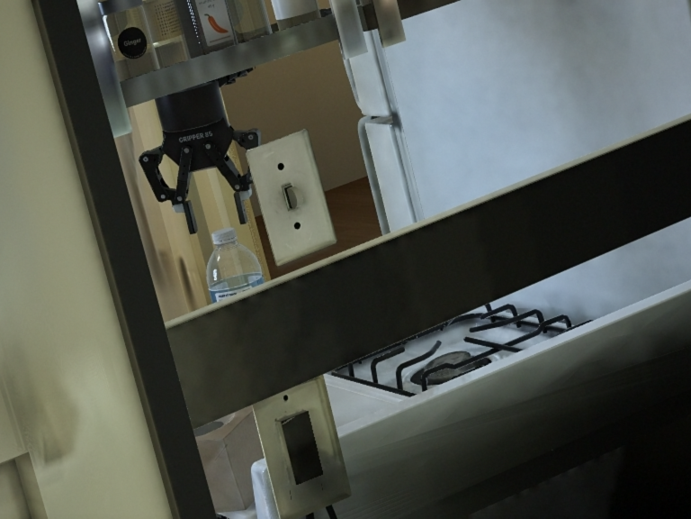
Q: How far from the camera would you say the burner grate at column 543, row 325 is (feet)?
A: 9.5
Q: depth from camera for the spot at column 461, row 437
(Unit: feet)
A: 8.1
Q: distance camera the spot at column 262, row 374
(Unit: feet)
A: 7.6
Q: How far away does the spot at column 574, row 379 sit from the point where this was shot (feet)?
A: 8.4
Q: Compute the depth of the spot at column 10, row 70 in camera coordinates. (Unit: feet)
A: 6.6
